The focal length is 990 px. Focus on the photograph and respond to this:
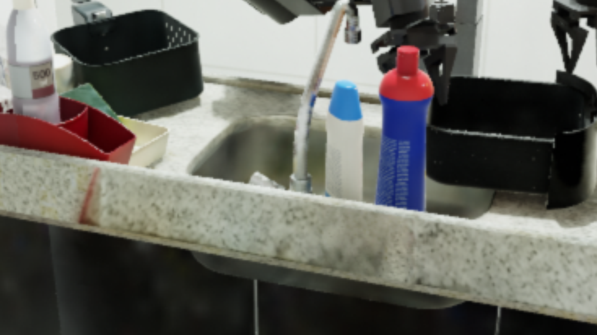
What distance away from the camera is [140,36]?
5.739 ft

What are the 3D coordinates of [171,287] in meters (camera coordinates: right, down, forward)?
(-0.242, 0.229, 1.890)

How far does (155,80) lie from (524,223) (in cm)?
63.3

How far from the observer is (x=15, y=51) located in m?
1.212

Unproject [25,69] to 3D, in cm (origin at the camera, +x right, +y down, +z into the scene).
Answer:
(-33.5, -12.1, 121.9)

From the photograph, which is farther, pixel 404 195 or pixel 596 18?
pixel 596 18

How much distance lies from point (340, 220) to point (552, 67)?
1.487 meters

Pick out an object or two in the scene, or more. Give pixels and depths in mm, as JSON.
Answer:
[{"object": "blue bottle", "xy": [402, 145], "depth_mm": 1179}, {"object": "translucent bottle", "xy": [33, 77], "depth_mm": 1224}, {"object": "black basket", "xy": [142, 57], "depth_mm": 1538}, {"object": "chrome faucet spout", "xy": [314, 82], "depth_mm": 1183}, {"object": "white bottle", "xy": [340, 156], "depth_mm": 1154}]

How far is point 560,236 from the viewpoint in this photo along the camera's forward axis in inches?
40.96

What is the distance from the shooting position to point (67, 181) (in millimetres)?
1241

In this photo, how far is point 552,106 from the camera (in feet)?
4.846

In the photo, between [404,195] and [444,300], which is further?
[444,300]

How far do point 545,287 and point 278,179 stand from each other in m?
0.653

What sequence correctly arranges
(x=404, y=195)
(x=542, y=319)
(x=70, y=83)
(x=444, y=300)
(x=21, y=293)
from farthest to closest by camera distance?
(x=21, y=293)
(x=542, y=319)
(x=70, y=83)
(x=444, y=300)
(x=404, y=195)

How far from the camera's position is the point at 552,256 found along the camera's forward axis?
1061 millimetres

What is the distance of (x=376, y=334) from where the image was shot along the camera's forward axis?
5.827 ft

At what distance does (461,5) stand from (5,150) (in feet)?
3.186

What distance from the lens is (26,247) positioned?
1863 mm
